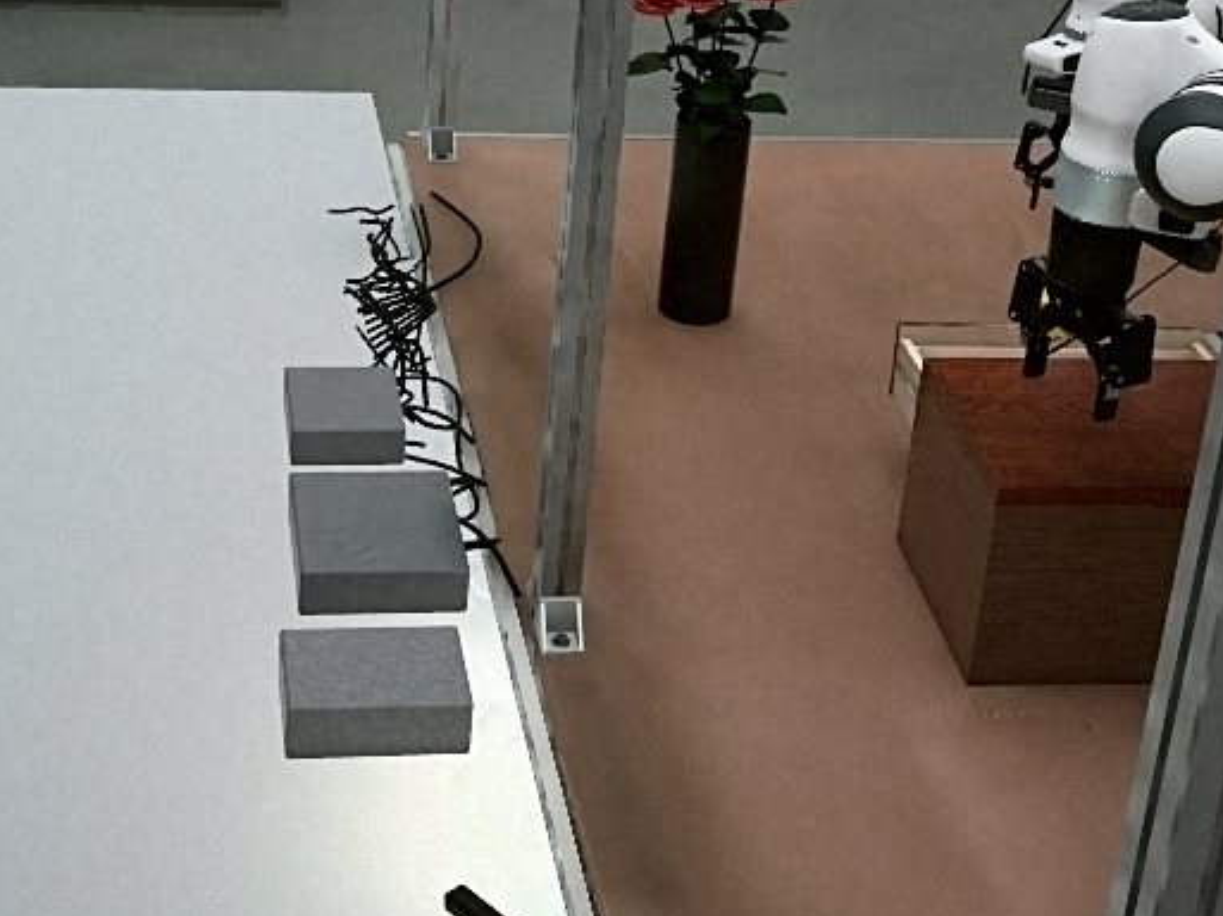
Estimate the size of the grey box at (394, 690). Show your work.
True span ≈ 16.5 cm
Opposite edges: (279, 694), (471, 689)
Apparent span = sqrt((471 - 279)^2 + (694 - 689)^2) = 192 px
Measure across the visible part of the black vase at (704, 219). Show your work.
True span ≈ 8.9 cm
Opposite edges: (665, 215), (741, 223)
Apparent span = sqrt((741 - 665)^2 + (223 - 215)^2) = 76 px
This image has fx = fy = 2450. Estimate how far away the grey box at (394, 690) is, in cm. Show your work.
Distance from the camera = focal length * true span / apparent span = 2450 * 16.5 / 192 = 210.5 cm
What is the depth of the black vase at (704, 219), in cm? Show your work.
Distance from the camera = focal length * true span / apparent span = 2450 * 8.9 / 76 = 286.9 cm
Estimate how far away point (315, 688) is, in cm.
209.7
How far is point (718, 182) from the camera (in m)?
2.834
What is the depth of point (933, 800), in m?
2.087
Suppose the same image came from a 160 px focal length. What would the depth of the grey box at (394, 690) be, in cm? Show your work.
Distance from the camera = focal length * true span / apparent span = 160 * 16.5 / 192 = 13.8 cm
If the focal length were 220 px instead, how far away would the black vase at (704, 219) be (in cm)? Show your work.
Distance from the camera = focal length * true span / apparent span = 220 * 8.9 / 76 = 25.8 cm
